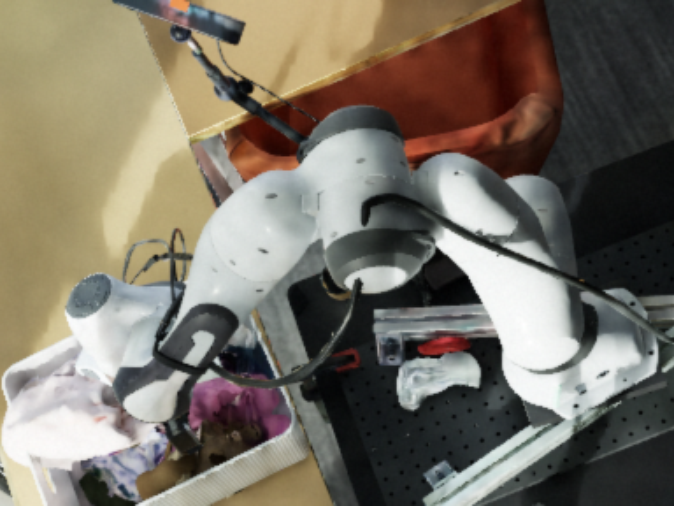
Query: The spot at pixel (92, 109) farther than the white plastic basket seen at (204, 485) by?
Result: by 0.41m
Query: Looking at this photo, is the spot at pixel (190, 116) or the spot at pixel (62, 401) farther from where the picture was taken?
Result: It would be the spot at pixel (190, 116).
Query: please estimate depth for the white cloth seen at (446, 369)
Result: It's 2.43m away.
Query: Range to the spot at pixel (641, 236)?
Result: Roughly 2.49m.
